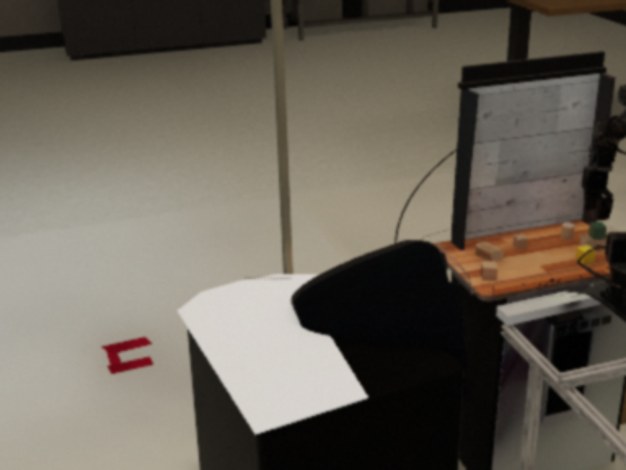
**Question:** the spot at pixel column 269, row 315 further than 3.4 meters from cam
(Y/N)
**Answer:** N

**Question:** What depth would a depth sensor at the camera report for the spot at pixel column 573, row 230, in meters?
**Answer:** 1.93

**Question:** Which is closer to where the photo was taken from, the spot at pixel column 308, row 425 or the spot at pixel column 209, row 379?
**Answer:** spot at pixel column 308, row 425

